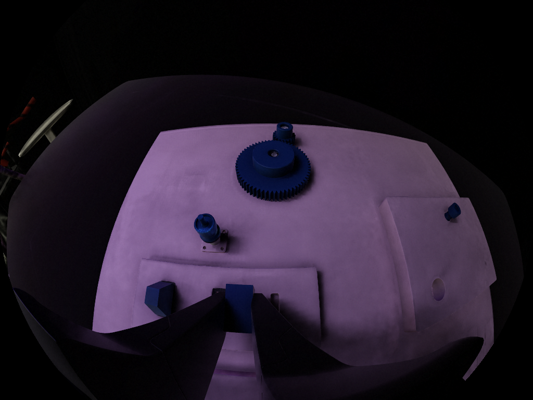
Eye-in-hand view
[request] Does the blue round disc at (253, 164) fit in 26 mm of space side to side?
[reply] No
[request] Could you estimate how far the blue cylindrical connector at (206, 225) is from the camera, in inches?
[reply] Approx. 4.0 in
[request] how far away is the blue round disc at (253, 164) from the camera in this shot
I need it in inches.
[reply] Approx. 5.7 in
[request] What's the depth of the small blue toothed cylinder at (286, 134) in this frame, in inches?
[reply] Approx. 6.4 in
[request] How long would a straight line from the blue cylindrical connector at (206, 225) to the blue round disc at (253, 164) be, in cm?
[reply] Approx. 6.5 cm
